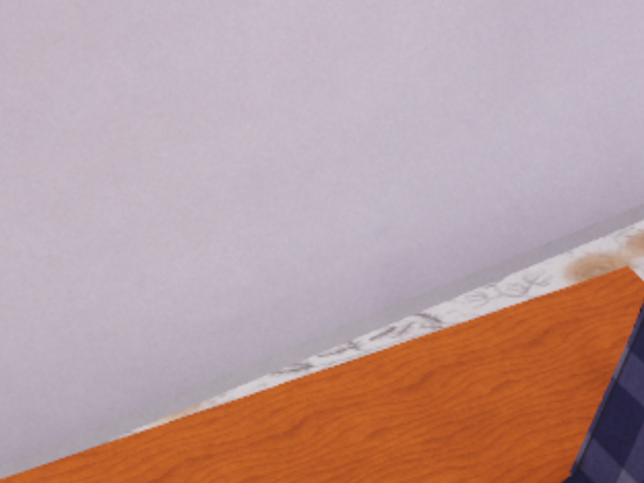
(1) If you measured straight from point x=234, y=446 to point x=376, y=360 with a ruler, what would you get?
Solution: 0.086 m
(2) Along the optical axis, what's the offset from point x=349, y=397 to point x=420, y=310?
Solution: 0.209 m
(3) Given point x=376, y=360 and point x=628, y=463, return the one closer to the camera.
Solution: Point x=628, y=463
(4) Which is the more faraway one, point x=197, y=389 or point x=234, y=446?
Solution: Point x=197, y=389
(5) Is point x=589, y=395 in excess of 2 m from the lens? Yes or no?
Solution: No
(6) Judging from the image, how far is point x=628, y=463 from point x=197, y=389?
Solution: 0.366 m
